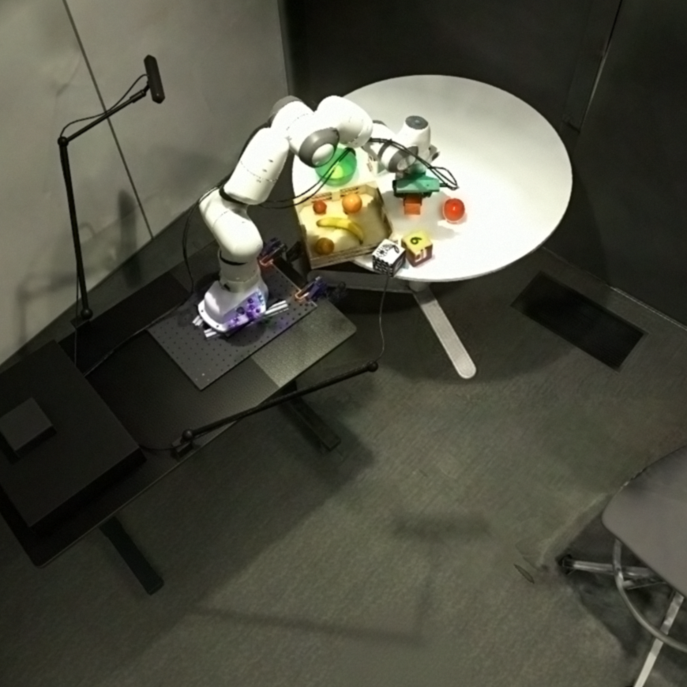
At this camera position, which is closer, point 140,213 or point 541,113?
point 541,113

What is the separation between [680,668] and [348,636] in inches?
43.47

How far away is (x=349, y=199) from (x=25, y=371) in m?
1.189

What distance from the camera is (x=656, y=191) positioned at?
291.5cm

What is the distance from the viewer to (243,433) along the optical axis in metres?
3.115

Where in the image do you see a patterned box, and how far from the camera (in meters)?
(390, 254), 2.546 meters

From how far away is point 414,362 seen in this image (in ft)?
10.744

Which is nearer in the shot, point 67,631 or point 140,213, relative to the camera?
point 67,631

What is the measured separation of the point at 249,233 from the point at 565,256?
1856mm

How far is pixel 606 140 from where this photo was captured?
290.2cm

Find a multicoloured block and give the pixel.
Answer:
(416, 244)

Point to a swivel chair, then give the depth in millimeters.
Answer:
(684,546), 2238 millimeters

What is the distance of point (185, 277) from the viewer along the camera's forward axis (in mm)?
2559

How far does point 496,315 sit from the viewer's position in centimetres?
338.9

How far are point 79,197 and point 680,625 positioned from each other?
274.7 centimetres

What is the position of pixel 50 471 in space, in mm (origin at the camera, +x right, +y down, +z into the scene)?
(-796, 347, 2101)

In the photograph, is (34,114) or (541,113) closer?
(34,114)

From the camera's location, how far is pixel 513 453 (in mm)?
3046

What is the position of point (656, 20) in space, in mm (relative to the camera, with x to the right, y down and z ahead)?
(966, -998, 2457)

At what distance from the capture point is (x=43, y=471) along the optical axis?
82.67 inches
